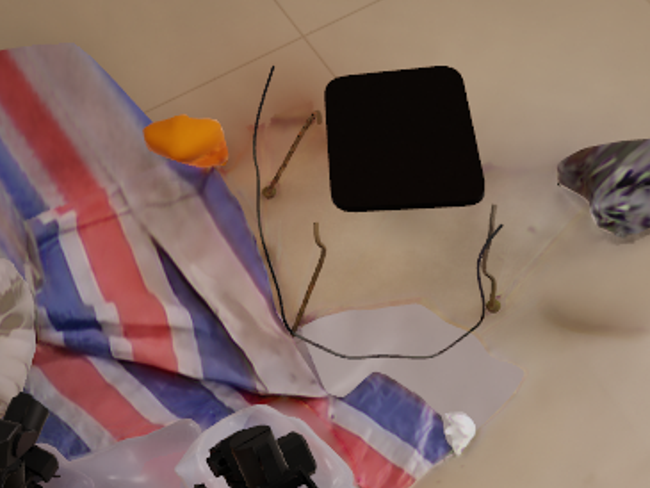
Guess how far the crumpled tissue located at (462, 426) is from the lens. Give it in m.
4.34

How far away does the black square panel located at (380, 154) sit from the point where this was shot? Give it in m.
4.35

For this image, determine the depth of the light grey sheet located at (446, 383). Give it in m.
4.41

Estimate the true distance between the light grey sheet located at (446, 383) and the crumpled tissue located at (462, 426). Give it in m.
0.10

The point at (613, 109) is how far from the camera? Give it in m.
4.75

